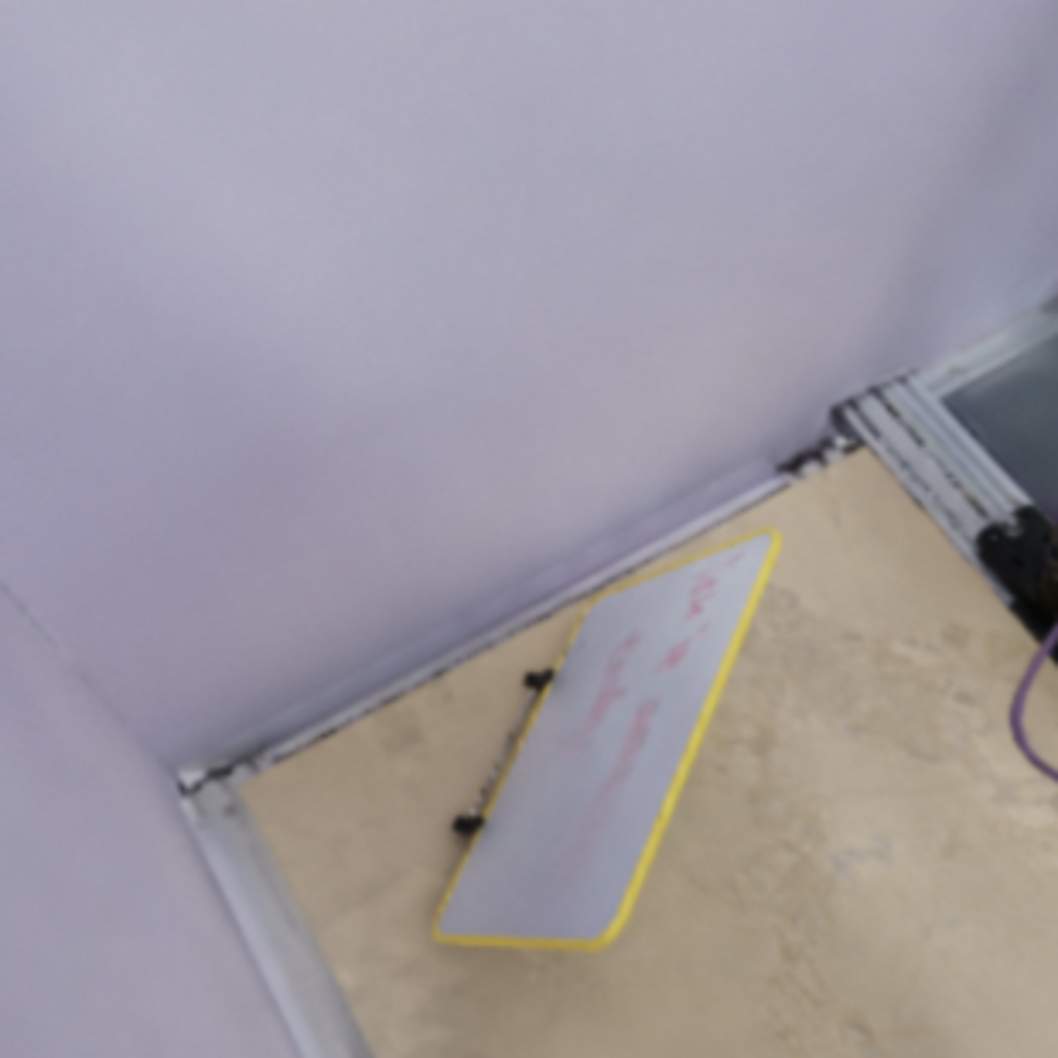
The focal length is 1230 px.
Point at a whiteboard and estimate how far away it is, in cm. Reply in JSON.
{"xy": [540, 824], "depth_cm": 95.9}
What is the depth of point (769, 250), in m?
0.993
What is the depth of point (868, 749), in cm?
110.4
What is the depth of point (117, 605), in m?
0.904
